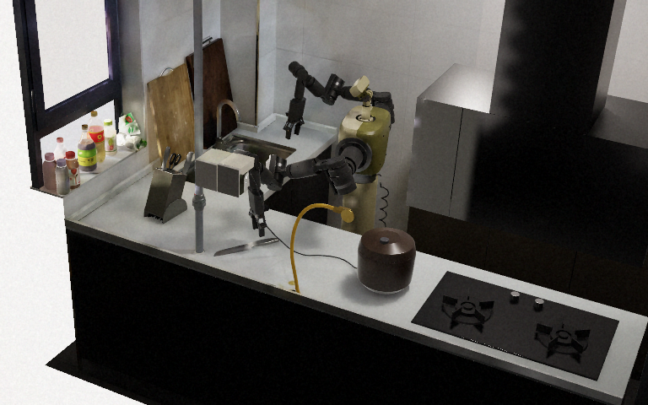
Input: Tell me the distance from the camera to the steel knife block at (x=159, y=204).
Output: ~4.27 meters
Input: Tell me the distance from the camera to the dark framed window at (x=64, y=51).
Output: ~4.14 meters
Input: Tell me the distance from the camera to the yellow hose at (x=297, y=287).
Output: ~3.84 meters
